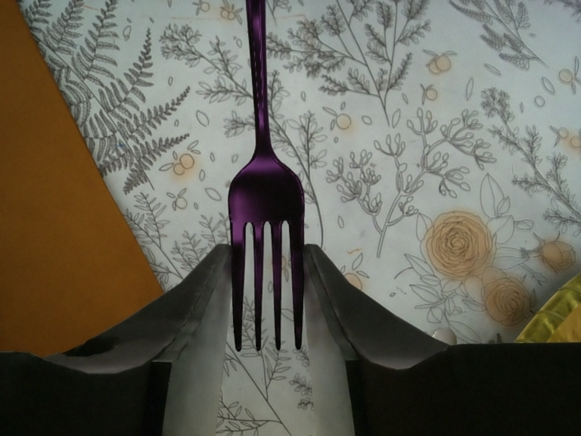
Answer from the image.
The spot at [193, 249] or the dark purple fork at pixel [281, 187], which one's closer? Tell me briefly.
It's the dark purple fork at pixel [281, 187].
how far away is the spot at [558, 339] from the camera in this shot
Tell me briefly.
Estimated at 24.0 centimetres.
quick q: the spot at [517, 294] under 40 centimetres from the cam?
Yes
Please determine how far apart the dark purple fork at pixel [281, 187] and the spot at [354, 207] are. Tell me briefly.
About 12.5 centimetres.
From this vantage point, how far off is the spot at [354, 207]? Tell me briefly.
26.4 centimetres.
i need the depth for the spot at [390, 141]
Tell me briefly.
The depth is 26.8 centimetres.
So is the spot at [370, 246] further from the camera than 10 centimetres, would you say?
Yes
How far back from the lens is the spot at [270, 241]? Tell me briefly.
Roughly 26.1 centimetres from the viewpoint.
